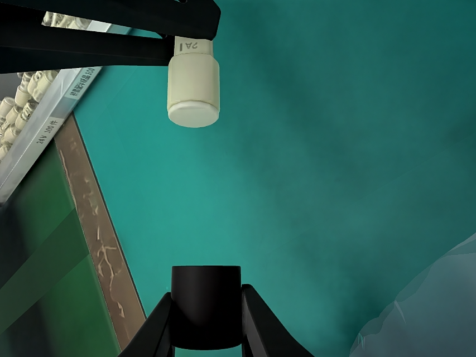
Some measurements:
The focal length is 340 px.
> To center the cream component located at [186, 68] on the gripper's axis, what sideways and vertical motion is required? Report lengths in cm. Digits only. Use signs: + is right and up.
-1, 7
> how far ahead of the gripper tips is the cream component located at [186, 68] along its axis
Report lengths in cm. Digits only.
4
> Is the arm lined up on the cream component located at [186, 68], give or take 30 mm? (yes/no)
no
